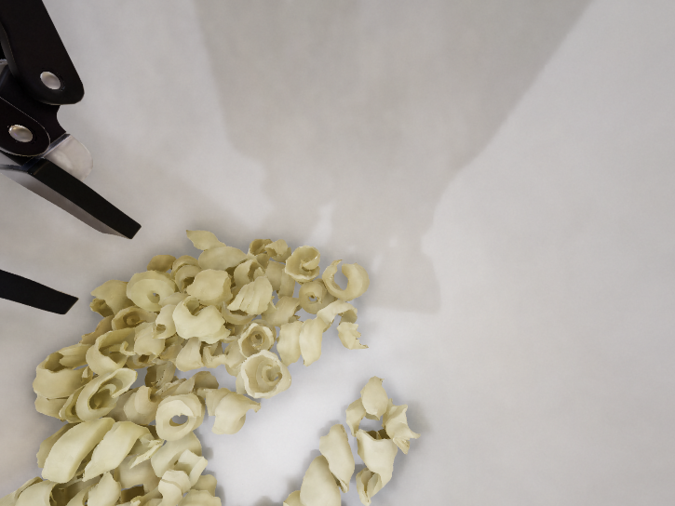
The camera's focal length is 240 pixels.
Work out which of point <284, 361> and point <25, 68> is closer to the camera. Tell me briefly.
Of point <284, 361> and point <25, 68>, the camera is closer to point <25, 68>.

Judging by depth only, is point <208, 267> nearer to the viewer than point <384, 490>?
No

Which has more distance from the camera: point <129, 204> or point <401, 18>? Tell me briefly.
Seen from the camera, of point <401, 18> and point <129, 204> the further one is point <129, 204>.

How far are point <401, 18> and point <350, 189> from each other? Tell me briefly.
A straight line from point <401, 18> to point <350, 189> would be 60 millimetres long.

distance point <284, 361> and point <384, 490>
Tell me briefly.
A string stretched from point <284, 361> to point <384, 490> would measure 62 millimetres.

